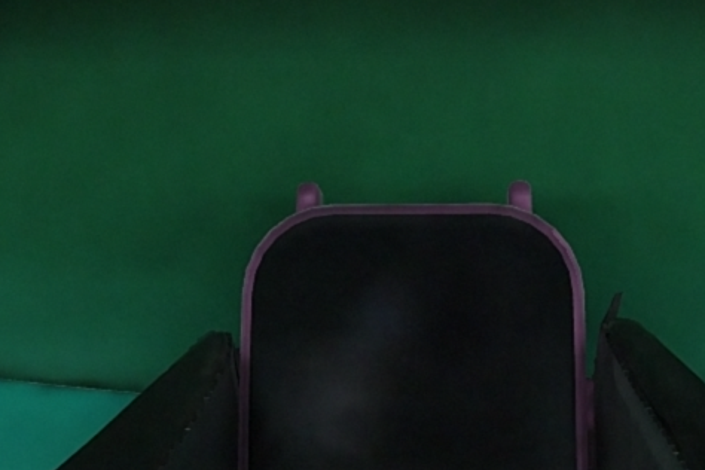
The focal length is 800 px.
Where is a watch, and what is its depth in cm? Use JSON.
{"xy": [430, 448], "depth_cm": 7.8}
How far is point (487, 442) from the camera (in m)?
0.08
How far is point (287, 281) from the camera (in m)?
0.08
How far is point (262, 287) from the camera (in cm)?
8.3
